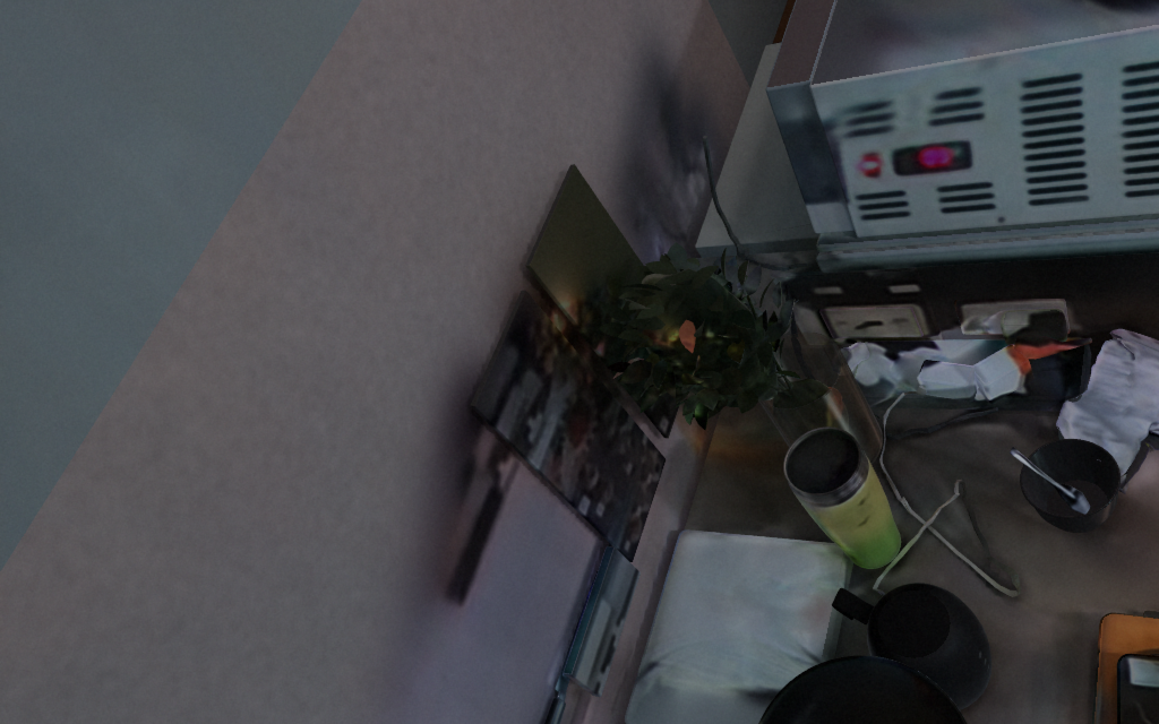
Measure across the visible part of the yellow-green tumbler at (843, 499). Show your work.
Actual span ≈ 8.4 cm
Edge pixels: (813, 520), (877, 477)
Span in pixels = √((877 − 813)² + (520 − 477)²) = 77 px
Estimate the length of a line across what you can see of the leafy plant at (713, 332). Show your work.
Actual span ≈ 21.9 cm
Edge pixels: (611, 370), (793, 304)
Span in pixels = √((793 − 611)² + (370 − 304)²) = 194 px
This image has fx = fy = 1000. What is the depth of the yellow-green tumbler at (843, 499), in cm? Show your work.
Depth = focal length × actual span / span in pixels = 1000 × 8.4 / 77 = 109.1 cm
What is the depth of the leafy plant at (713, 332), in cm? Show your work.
Depth = focal length × actual span / span in pixels = 1000 × 21.9 / 194 = 112.9 cm
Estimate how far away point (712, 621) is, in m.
1.23
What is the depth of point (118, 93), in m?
0.72
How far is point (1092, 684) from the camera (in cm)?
101.5
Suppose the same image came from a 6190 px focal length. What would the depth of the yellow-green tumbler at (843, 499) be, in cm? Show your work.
Depth = focal length × actual span / span in pixels = 6190 × 8.4 / 77 = 675.3 cm
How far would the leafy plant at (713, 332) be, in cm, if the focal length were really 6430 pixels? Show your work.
Depth = focal length × actual span / span in pixels = 6430 × 21.9 / 194 = 725.9 cm
